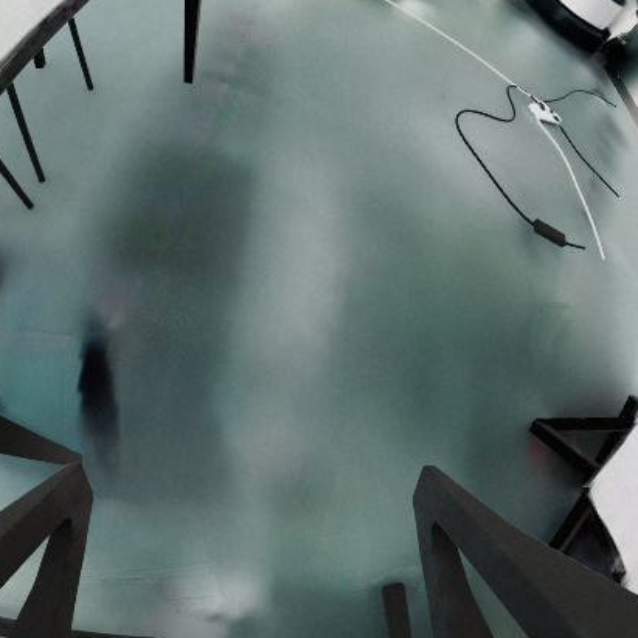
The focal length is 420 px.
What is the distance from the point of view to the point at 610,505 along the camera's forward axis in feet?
2.443

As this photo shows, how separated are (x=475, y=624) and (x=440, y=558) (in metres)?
0.020

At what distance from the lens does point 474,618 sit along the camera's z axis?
7.8 cm

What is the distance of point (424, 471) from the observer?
0.333ft

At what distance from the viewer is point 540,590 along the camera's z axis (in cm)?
5.0

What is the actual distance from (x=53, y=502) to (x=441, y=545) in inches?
3.66

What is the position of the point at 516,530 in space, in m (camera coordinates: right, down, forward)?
(0.040, 0.040, 0.069)

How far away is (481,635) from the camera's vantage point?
0.245ft

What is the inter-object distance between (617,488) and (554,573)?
1043 mm

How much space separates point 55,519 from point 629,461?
1157 millimetres

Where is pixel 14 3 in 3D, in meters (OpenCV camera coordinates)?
(-0.156, -0.176, 0.137)

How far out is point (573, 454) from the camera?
0.883 metres

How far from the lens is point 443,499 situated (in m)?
0.088

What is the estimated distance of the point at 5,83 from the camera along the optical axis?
129 millimetres

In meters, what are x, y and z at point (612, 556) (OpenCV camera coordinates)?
(0.714, 0.539, 0.709)

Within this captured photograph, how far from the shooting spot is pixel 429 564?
0.091 meters
